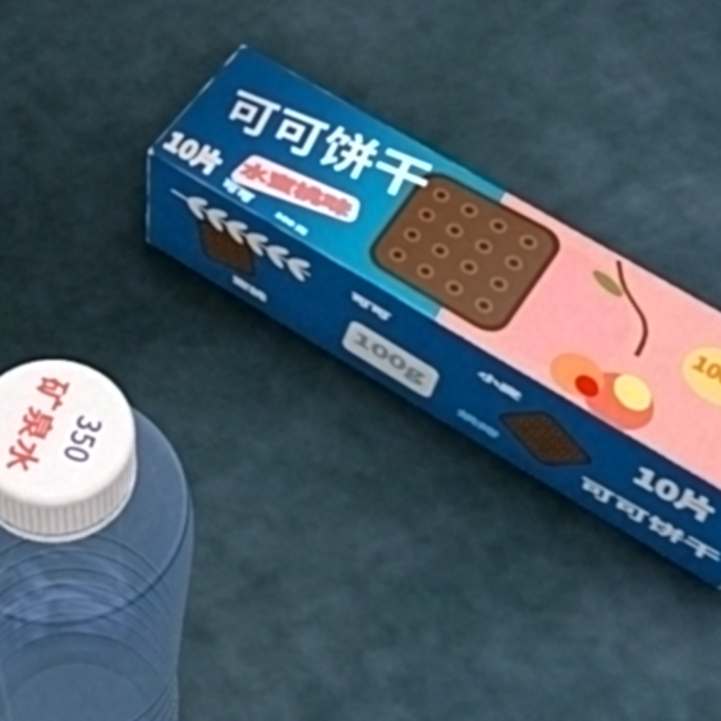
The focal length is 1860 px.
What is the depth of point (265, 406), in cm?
57.0
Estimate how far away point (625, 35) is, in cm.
63.1
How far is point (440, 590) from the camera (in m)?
0.542
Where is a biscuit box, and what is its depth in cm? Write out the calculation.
Position in the image: (641, 365)
Endpoints: (419, 406), (538, 210)
Size in the image = sqrt((538 - 419)**2 + (406 - 210)**2) = 229 px
Physical size ~ 6.7 cm
Depth = focal length * physical size / size in the image = 1860 * 6.7 / 229 = 54.4 cm
